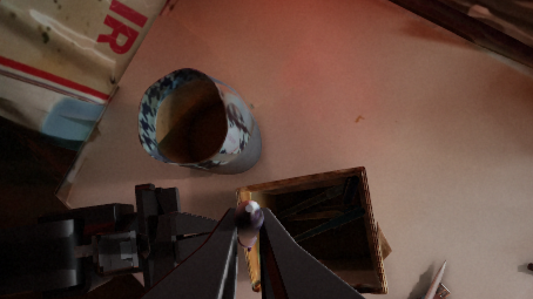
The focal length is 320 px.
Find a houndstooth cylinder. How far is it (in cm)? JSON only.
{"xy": [198, 117], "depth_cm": 52.1}
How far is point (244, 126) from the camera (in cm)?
40.8
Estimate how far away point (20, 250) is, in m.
0.28
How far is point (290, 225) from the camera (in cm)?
46.4
